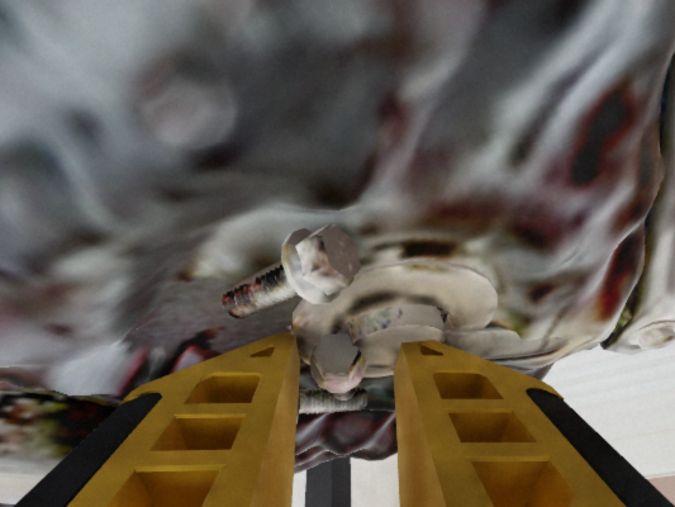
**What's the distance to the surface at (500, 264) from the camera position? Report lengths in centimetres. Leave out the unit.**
7.8

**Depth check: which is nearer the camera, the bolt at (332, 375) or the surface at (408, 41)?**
surface at (408, 41)

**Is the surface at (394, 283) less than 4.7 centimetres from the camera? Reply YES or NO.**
NO

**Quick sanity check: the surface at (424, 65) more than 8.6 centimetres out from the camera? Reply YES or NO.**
NO

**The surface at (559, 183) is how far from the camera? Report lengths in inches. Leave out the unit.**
2.6

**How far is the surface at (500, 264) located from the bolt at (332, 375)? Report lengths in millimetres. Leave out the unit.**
43

